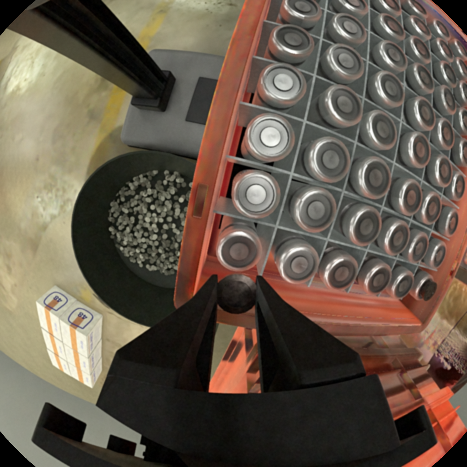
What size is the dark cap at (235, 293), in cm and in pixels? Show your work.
Physical span ≈ 2.1 cm
Edges: (217, 293), (256, 293)
Apparent span = 256 - 217 = 39 px
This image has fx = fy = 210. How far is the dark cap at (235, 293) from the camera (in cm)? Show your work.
Depth = focal length * physical span / apparent span = 210 * 2.1 / 39 = 11.3 cm
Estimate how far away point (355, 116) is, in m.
0.117
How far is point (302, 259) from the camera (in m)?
0.151
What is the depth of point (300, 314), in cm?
6.8
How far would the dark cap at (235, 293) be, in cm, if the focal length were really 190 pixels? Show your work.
Depth = focal length * physical span / apparent span = 190 * 2.1 / 39 = 10.2 cm
